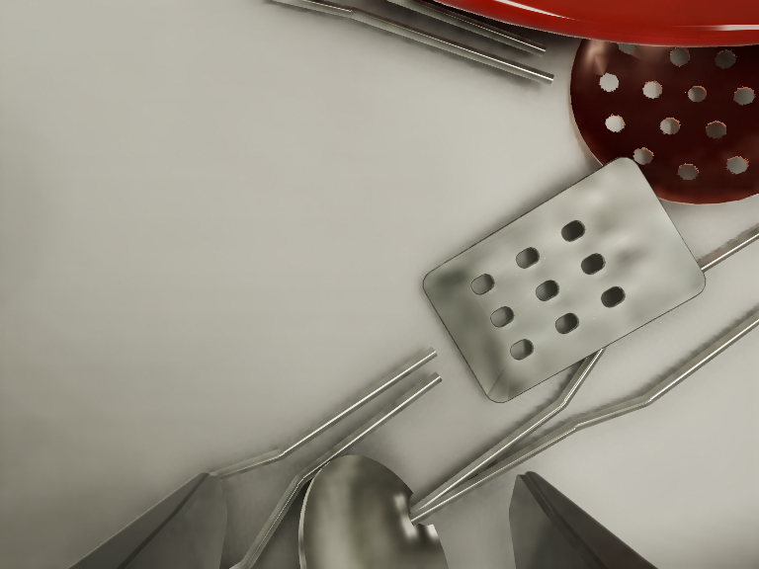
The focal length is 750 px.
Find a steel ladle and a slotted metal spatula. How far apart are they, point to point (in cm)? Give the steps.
Steel ladle: pixel (338, 527), depth ≈ 12.8 cm
Slotted metal spatula: pixel (615, 203), depth ≈ 13.5 cm
Difference in the image plane ≈ 7.5 cm
Depth difference = 13.5 - 12.8 = 0.7 cm
Distance = sqrt(difference in the image plane^2 + depth difference^2) = sqrt(7.5^2 + 0.7^2) = 7.5 cm
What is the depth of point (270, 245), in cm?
13.9
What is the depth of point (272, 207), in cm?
14.0
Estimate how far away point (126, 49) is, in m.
0.140
